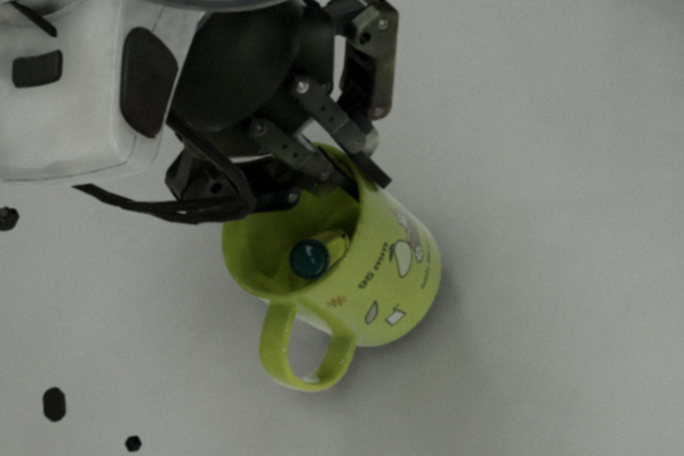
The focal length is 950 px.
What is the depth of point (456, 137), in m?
0.600
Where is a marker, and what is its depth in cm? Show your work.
Pixel: (312, 252)
Opposite edges: (303, 239), (330, 266)
Size in pixels = sqrt((330 - 303)**2 + (266 - 239)**2) = 38 px
Actual size ~ 1.8 cm
Distance = focal length * actual size / size in pixels = 950 * 1.8 / 38 = 45.0 cm
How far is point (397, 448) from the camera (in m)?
0.536
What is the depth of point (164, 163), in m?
0.687
